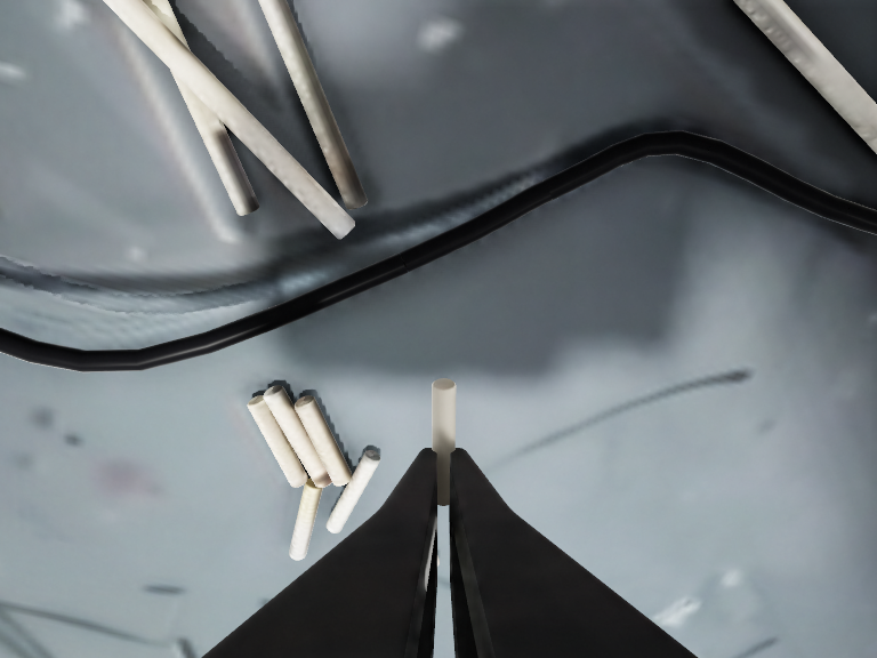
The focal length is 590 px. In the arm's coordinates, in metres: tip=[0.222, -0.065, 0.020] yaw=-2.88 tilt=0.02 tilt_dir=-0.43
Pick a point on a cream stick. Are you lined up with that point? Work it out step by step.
Cream stick: at (193, 69)
Spot straight below the gripper: (444, 377)
Gap right in the picture ≈ -0.050 m
Gap up in the picture ≈ 0.077 m
Picture right, in the arm's axes = (cos(yaw), sin(yaw)) = (cos(-2.88), sin(-2.88)) = (-0.966, -0.259)
Picture up, in the arm's axes = (-sin(yaw), cos(yaw)) = (0.259, -0.966)
Move = gap right × picture right + gap up × picture up = -0.050 × (-0.966, -0.259) + 0.077 × (0.259, -0.966) = (0.068, -0.061) m
Goal = tip + move = (0.222, -0.065) + (0.068, -0.061) = (0.290, -0.126) m
Distance to move = √(0.068² + (-0.061)²) = 0.091 m
Lined up (within 0.02 m)? 0.091 ≥ 0.02, so no
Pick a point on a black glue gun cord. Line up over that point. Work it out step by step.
Black glue gun cord: at (511, 213)
Spot straight below the gripper: (444, 377)
Gap right in the picture ≈ 0.015 m
Gap up in the picture ≈ 0.047 m
Picture right, in the arm's axes = (cos(yaw), sin(yaw)) = (cos(-2.88), sin(-2.88)) = (-0.966, -0.259)
Picture up, in the arm's axes = (-sin(yaw), cos(yaw)) = (0.259, -0.966)
Move = gap right × picture right + gap up × picture up = 0.015 × (-0.966, -0.259) + 0.047 × (0.259, -0.966) = (-0.002, -0.049) m
Goal = tip + move = (0.222, -0.065) + (-0.002, -0.049) = (0.220, -0.114) m
Distance to move = √((-0.002)² + (-0.049)²) = 0.049 m
Lined up before moving (within 0.02 m)? 0.049 ≥ 0.02, so no
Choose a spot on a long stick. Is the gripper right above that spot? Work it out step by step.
Long stick: at (774, 18)
Spot straight below the gripper: (444, 377)
Gap right in the picture ≈ 0.065 m
Gap up in the picture ≈ 0.085 m
Picture right, in the arm's axes = (cos(yaw), sin(yaw)) = (cos(-2.88), sin(-2.88)) = (-0.966, -0.259)
Picture up, in the arm's axes = (-sin(yaw), cos(yaw)) = (0.259, -0.966)
Move = gap right × picture right + gap up × picture up = 0.065 × (-0.966, -0.259) + 0.085 × (0.259, -0.966) = (-0.041, -0.099) m
Goal = tip + move = (0.222, -0.065) + (-0.041, -0.099) = (0.181, -0.164) m
Distance to move = √((-0.041)² + (-0.099)²) = 0.107 m
Lined up (within 0.02 m)? 0.107 ≥ 0.02, so no
